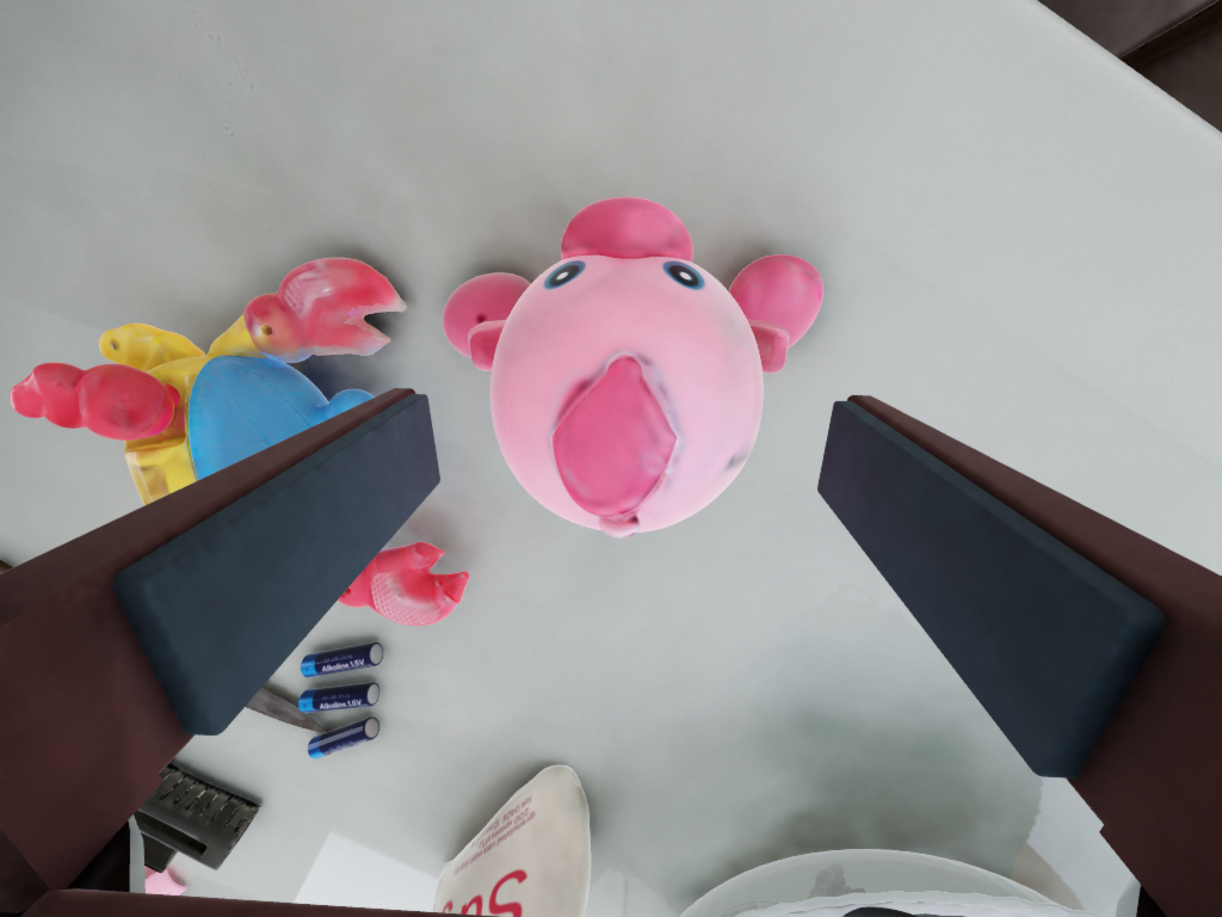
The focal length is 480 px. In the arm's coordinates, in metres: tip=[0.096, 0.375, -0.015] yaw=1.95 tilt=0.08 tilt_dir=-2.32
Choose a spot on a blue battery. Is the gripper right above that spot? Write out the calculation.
Blue battery: at (344, 701)
Where the gripper would land: (634, 383)
Gap right in the picture: about -0.182 m
Gap up in the picture: about -0.217 m
Picture right, in the arm's axes = (cos(yaw), sin(yaw)) = (cos(1.95), sin(1.95)) = (-0.370, 0.929)
Picture up, in the arm's axes = (-sin(yaw), cos(yaw)) = (-0.929, -0.370)
Move = gap right * picture right + gap up * picture up = -0.182 * (-0.370, 0.929) + (-0.217) * (-0.929, -0.370) = (0.269, -0.089) m
New position = tip + move = (0.096, 0.375) + (0.269, -0.089) = (0.365, 0.286) m
Distance to move = sqrt(0.269^2 + (-0.089)^2) = 0.283 m
Lined up (within 0.02 m)? 0.283 >= 0.02, so no
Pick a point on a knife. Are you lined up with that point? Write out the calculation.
Knife: at (288, 712)
Where the gripper would land: (634, 383)
Gap right in the picture: about -0.229 m
Gap up in the picture: about -0.238 m
Picture right, in the arm's axes = (cos(yaw), sin(yaw)) = (cos(1.95), sin(1.95)) = (-0.370, 0.929)
Picture up, in the arm's axes = (-sin(yaw), cos(yaw)) = (-0.929, -0.370)
Move = gap right * picture right + gap up * picture up = -0.229 * (-0.370, 0.929) + (-0.238) * (-0.929, -0.370) = (0.306, -0.125) m
New position = tip + move = (0.096, 0.375) + (0.306, -0.125) = (0.402, 0.250) m
Distance to move = sqrt(0.306^2 + (-0.125)^2) = 0.331 m
Lined up (within 0.02 m)? 0.331 >= 0.02, so no
